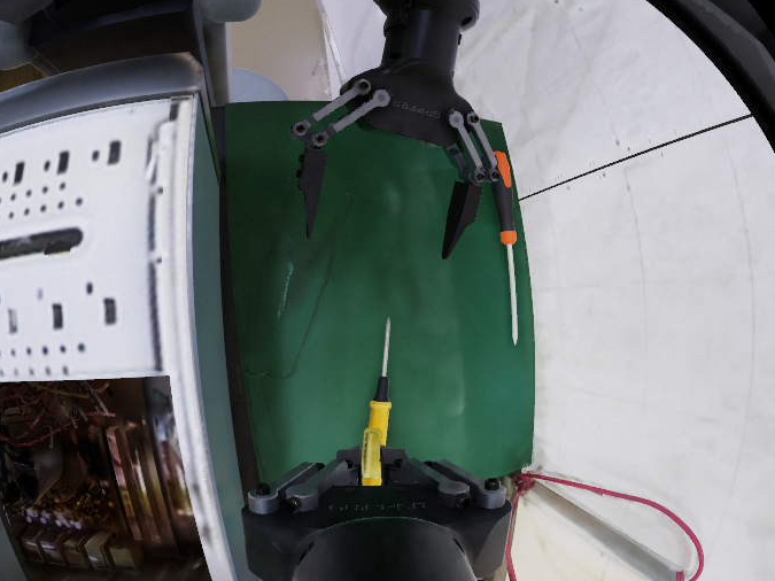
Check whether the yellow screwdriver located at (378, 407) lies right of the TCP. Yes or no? Yes.
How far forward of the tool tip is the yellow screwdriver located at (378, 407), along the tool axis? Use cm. 9.9 centimeters.
